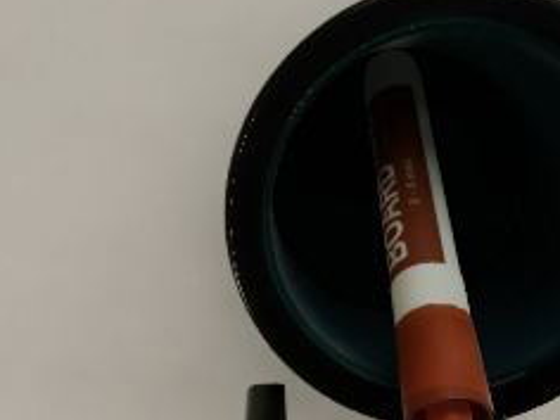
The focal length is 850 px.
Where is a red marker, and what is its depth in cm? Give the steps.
Location: (406, 236)
Opposite edges: (377, 188), (441, 179)
Size in the image = √((441 - 377)² + (188 - 179)²) = 65 px
Real size ≈ 1.7 cm
Depth = focal length × real size / size in the image = 850 × 1.7 / 65 = 22.2 cm
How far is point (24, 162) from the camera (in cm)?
28.5
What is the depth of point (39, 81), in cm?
27.9
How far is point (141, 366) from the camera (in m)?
0.30
